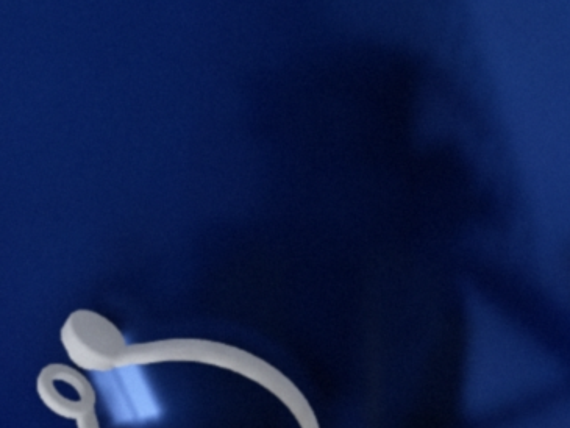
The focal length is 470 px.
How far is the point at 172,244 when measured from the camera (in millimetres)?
79

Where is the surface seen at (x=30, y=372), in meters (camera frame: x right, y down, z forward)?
(-0.054, 0.033, 0.084)

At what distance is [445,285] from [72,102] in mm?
74

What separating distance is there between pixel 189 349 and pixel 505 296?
0.182ft

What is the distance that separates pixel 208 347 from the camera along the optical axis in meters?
0.07

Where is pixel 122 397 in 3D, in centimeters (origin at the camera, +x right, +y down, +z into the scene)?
(-3.2, 3.6, 8.3)

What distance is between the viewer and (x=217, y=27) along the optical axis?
7.4 centimetres

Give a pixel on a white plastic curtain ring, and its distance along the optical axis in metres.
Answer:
[92, 347], 0.070 metres

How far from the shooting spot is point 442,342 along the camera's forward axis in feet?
0.26

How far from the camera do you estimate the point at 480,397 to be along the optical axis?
7.9 centimetres

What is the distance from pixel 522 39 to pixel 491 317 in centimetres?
5.0

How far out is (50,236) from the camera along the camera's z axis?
0.08m

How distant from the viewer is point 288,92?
0.07 meters

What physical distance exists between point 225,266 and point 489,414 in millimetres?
58

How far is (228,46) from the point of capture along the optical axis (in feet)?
0.24
